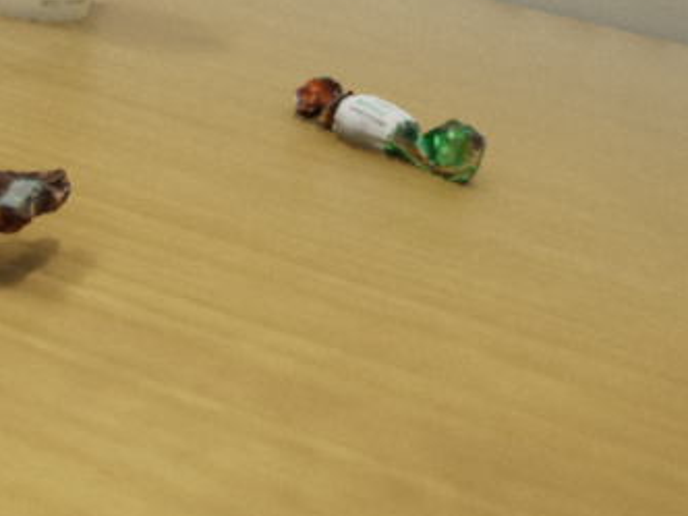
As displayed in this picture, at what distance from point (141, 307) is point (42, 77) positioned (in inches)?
5.08

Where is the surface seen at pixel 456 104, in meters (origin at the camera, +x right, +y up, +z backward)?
(0.046, 0.066, -0.327)

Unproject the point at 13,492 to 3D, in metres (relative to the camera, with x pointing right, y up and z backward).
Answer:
(-0.038, -0.027, -0.081)

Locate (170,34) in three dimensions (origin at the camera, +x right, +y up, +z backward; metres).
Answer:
(-0.078, 0.101, -0.316)

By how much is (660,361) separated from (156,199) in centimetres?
10.6

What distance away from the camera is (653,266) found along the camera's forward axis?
0.686 feet

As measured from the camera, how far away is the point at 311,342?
5.05 inches

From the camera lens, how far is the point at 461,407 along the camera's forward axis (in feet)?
0.411

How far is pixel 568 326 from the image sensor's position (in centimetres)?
16.3

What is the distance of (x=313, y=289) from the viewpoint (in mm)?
145

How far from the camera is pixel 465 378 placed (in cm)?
13.3

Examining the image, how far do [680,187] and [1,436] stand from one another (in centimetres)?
26.3

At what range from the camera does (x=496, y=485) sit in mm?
111

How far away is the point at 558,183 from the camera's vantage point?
256mm

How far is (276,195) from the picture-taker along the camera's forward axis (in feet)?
0.597
